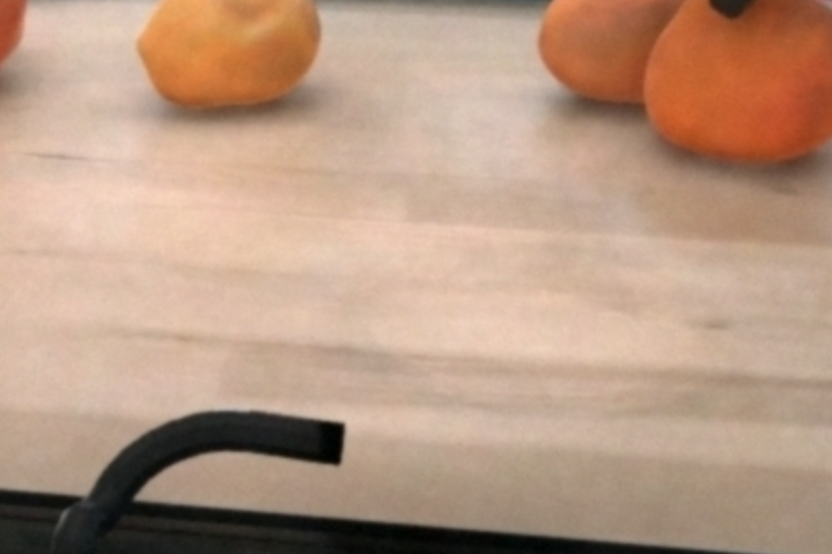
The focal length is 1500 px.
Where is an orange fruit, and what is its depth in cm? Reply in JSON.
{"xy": [763, 68], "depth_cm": 51.0}
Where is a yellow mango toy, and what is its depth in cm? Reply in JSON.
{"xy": [203, 35], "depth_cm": 56.1}
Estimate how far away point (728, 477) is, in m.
0.336
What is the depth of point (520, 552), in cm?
29.2
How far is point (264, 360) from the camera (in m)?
0.388
